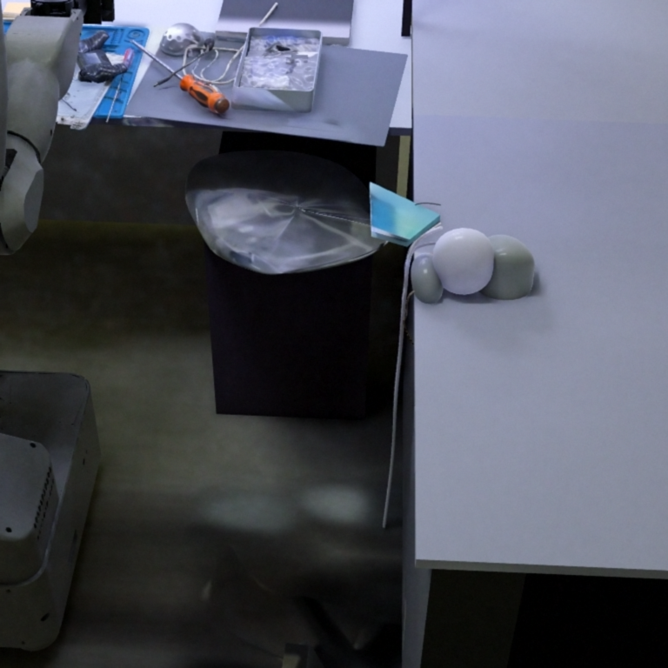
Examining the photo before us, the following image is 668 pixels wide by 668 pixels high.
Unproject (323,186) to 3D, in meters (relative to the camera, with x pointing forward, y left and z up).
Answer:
(2.442, 0.021, 0.285)

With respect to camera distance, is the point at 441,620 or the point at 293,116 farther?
the point at 293,116

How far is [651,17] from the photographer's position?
8.113ft

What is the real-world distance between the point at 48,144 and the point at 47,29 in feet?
0.692

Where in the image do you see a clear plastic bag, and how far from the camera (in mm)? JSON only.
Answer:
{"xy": [277, 213], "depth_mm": 2387}

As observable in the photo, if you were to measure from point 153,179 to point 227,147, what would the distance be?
0.547 m

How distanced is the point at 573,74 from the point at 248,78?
1.956ft

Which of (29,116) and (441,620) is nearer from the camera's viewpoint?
(441,620)

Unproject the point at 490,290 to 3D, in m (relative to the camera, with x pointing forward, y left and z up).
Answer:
(1.876, -0.231, 0.065)

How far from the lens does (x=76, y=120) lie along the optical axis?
2.234 metres

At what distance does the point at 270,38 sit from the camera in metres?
2.394

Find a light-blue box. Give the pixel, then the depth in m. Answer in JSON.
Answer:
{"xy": [396, 224], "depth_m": 1.982}

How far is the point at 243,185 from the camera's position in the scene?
2.422 meters

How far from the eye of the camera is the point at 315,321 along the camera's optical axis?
2519mm

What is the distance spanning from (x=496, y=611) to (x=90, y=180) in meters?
1.823

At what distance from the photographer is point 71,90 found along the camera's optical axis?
2.299m

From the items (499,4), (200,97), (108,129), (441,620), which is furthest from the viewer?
(108,129)

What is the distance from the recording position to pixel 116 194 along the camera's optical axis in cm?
312.3

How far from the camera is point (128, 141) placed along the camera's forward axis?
118.53 inches

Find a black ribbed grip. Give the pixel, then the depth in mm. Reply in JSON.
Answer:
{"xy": [90, 50], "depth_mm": 2370}
